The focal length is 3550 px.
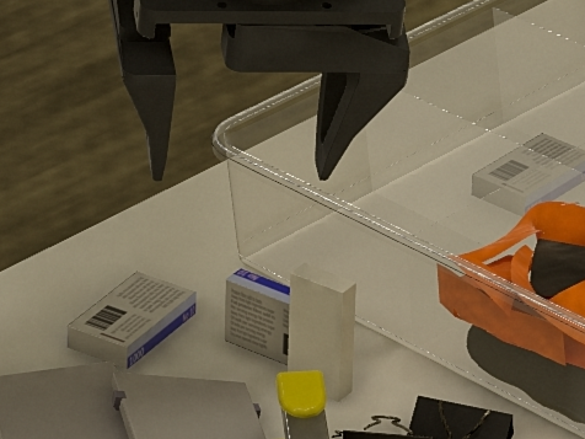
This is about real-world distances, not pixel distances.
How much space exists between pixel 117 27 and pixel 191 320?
19.2 centimetres

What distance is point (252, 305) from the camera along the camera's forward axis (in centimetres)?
148.2

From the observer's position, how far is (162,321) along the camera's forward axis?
1495 mm

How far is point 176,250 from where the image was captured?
1564 millimetres

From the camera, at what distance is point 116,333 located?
4.864 ft

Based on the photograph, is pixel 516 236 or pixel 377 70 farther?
pixel 516 236

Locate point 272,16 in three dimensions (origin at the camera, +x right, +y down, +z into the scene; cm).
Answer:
(-0.8, -7.6, 133.8)

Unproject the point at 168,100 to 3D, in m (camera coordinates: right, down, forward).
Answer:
(-0.047, -0.046, 1.359)

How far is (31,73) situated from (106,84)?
7.3 cm

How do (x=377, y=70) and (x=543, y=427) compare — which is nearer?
(x=377, y=70)

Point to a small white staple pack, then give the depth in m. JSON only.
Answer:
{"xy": [314, 287], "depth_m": 1.442}

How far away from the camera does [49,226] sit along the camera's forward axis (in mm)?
3053

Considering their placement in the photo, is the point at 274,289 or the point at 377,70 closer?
the point at 377,70

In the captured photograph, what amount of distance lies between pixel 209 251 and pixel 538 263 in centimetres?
16.9

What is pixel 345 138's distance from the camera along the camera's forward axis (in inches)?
54.97

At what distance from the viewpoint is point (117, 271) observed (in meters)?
1.547

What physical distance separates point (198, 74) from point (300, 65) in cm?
195.1

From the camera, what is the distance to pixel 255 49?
4.412 ft
